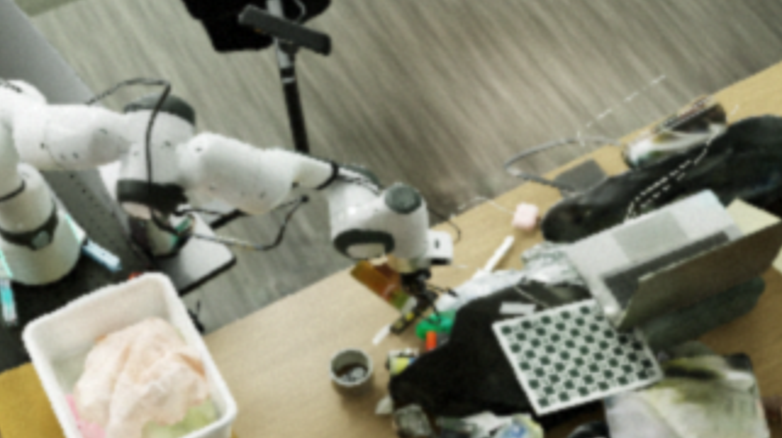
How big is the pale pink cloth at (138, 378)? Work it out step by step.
True size ≈ 21.4 cm
Edges: (80, 418), (187, 346)
Size in pixels = √((187 - 80)² + (418 - 346)²) = 129 px
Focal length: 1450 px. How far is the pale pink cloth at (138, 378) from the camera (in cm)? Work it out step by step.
Depth = focal length · true size / size in pixels = 1450 · 21.4 / 129 = 240.5 cm
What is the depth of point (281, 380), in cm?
288.0
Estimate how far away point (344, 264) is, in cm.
390.8
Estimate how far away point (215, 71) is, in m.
4.286
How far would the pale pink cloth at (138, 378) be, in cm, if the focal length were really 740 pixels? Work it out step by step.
Depth = focal length · true size / size in pixels = 740 · 21.4 / 129 = 122.8 cm
